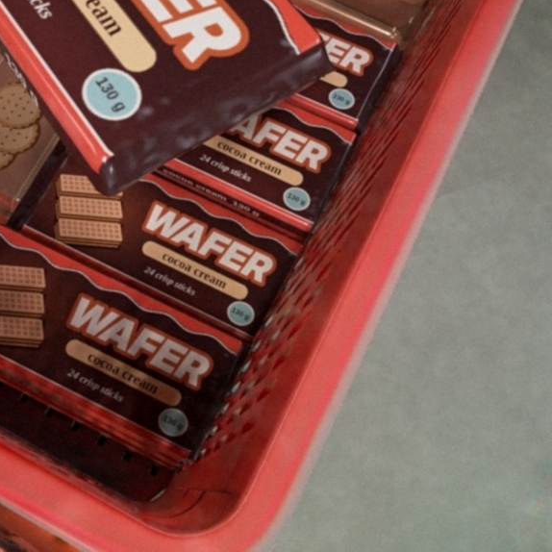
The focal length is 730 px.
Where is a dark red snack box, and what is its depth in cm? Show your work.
Location: (122, 364)
Endpoints: (53, 394), (111, 277)
Size in pixels = sqrt((111 - 53)**2 + (394 - 277)**2) = 131 px
Actual size ~ 8.5 cm
Depth = focal length * actual size / size in pixels = 730 * 8.5 / 131 = 47.4 cm
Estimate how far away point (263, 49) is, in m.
0.226
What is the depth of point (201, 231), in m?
0.524
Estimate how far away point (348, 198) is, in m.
0.398
